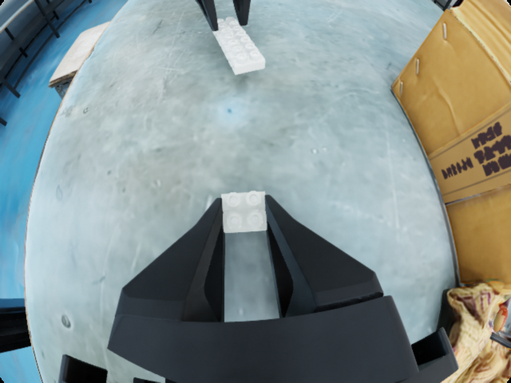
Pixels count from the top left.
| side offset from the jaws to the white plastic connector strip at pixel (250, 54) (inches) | right by 0.4 |
